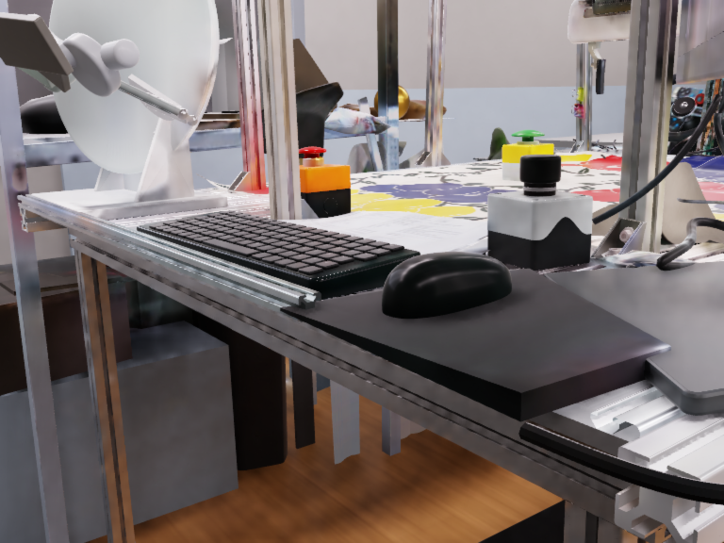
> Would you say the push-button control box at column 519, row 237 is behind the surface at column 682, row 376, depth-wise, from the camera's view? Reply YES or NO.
YES
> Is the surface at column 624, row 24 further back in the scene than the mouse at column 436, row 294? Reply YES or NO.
YES
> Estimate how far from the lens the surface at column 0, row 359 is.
roughly 160.2 centimetres
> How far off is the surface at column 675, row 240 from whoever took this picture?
roughly 74.3 centimetres
